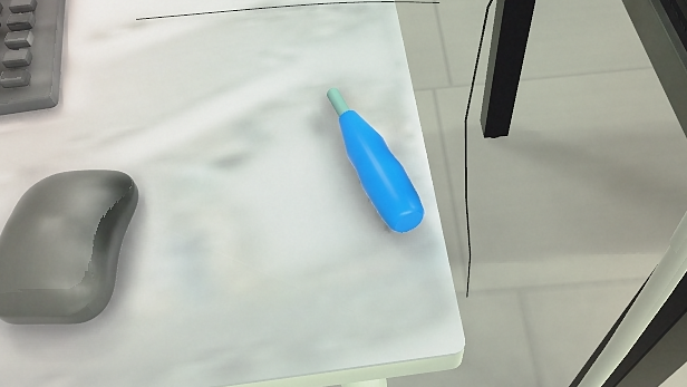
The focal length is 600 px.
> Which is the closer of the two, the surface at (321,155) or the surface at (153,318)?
surface at (153,318)
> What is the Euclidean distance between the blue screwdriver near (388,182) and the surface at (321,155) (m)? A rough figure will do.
0.06
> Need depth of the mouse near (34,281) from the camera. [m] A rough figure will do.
0.29
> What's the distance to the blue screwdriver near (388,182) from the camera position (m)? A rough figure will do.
0.32
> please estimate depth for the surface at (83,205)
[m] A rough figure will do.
0.32
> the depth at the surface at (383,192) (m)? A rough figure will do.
0.31
